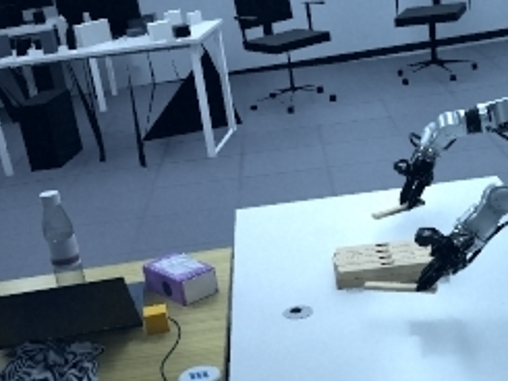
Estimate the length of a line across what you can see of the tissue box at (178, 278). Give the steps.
Physical size ≈ 17.0 cm
Endpoints: (143, 266), (217, 292)
Size in the image = √((217 − 143)² + (292 − 266)²) = 78 px
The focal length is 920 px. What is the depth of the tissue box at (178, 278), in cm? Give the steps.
Depth = focal length × physical size / size in the image = 920 × 17.0 / 78 = 200.5 cm
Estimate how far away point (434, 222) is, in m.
2.205
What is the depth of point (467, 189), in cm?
240.3
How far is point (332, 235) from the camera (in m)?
2.191
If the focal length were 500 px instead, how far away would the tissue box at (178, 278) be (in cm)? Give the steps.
Depth = focal length × physical size / size in the image = 500 × 17.0 / 78 = 109.0 cm
